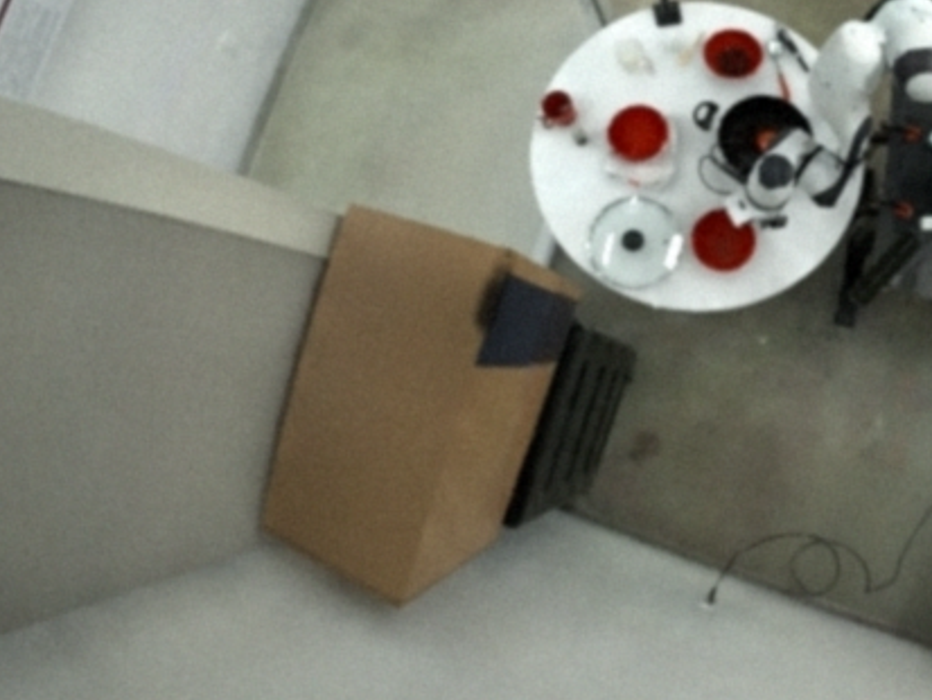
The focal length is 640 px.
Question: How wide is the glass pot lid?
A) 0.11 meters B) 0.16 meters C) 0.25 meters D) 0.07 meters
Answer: C

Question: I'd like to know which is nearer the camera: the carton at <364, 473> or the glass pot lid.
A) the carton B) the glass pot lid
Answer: A

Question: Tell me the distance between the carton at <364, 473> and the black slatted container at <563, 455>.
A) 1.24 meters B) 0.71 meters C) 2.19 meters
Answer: B

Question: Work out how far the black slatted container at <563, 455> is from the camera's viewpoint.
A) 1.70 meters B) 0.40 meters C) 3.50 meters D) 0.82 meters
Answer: A

